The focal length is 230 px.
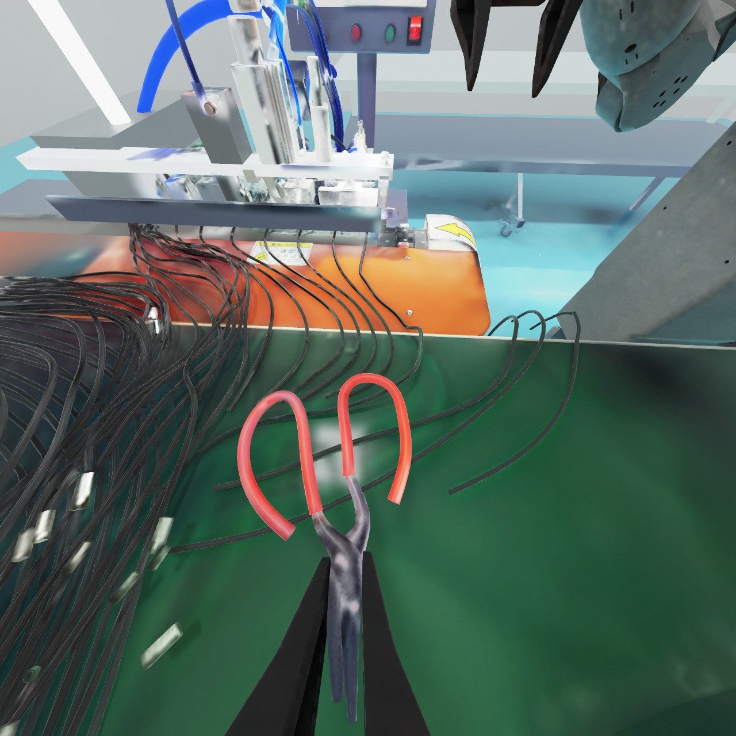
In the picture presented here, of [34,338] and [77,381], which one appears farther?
[34,338]

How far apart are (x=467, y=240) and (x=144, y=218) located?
1.467ft

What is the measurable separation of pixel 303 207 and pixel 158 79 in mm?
258

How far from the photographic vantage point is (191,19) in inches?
9.98

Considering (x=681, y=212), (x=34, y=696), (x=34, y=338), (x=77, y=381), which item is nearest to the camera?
(x=34, y=696)

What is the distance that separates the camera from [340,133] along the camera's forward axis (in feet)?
1.414

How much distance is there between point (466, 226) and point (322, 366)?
302 millimetres

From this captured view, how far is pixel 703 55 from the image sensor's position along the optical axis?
33.3cm

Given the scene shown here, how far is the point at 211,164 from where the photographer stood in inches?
10.64

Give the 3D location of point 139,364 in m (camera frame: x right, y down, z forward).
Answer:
(-0.209, -0.003, 0.212)

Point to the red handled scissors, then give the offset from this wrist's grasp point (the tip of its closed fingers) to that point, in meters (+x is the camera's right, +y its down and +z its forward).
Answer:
(347, 594), offset (0.001, 0.005, -0.007)

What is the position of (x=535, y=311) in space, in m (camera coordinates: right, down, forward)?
(0.198, -0.066, 0.275)

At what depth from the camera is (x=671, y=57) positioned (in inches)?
12.56

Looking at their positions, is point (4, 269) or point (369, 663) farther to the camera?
point (4, 269)

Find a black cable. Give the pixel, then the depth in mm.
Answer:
(397, 384), 188 mm

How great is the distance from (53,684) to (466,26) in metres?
0.484

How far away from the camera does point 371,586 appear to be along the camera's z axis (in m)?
0.075

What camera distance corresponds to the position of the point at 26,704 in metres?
0.110

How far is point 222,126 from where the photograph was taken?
0.240m
